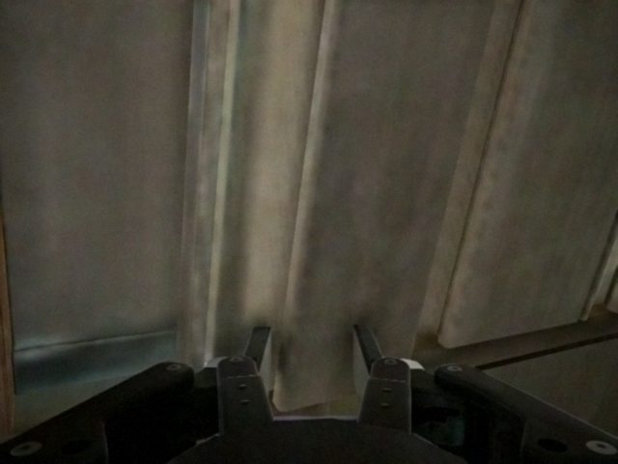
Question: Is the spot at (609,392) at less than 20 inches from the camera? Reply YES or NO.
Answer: YES

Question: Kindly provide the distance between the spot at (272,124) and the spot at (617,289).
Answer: 11.3 inches

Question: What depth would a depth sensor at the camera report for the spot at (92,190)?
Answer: 6.8 inches

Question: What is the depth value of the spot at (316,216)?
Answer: 6.8 inches

